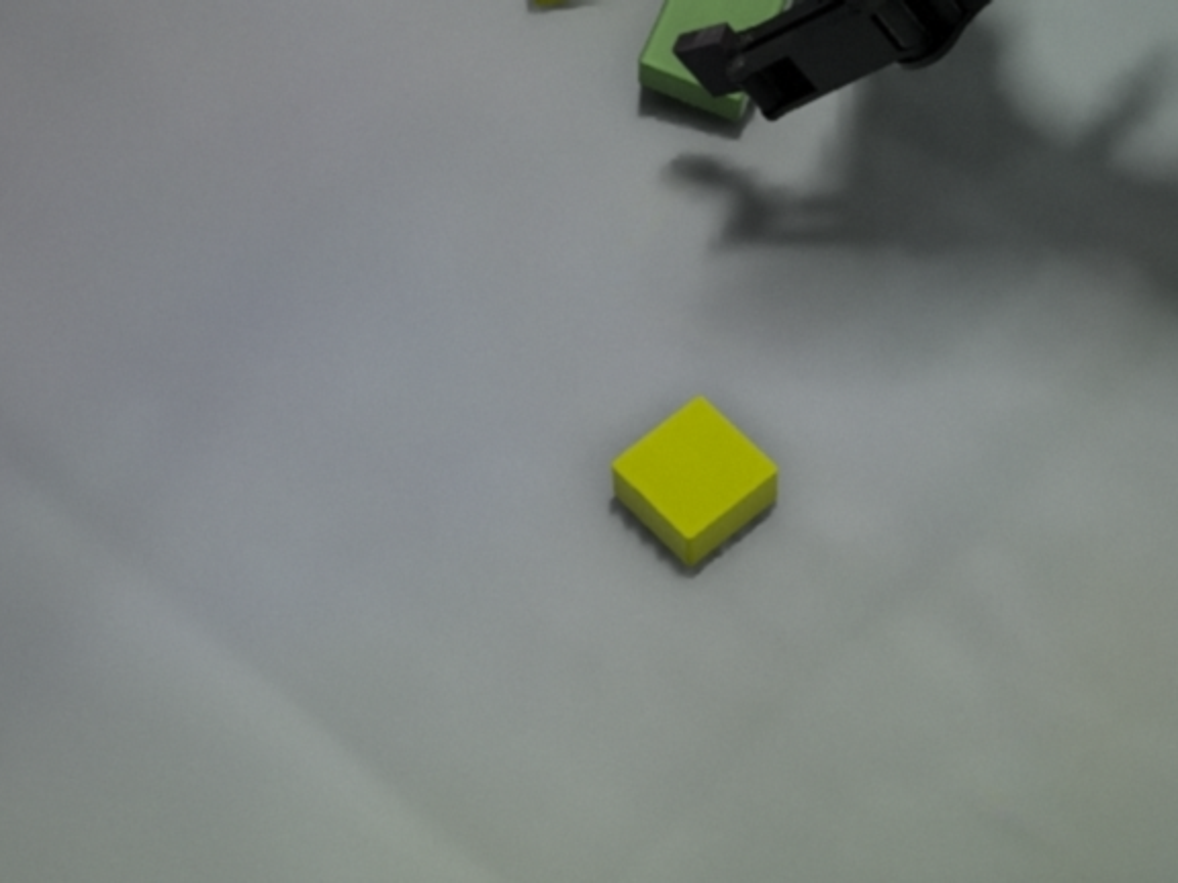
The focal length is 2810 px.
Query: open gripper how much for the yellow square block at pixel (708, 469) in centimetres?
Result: That'd be about 3.3 cm.
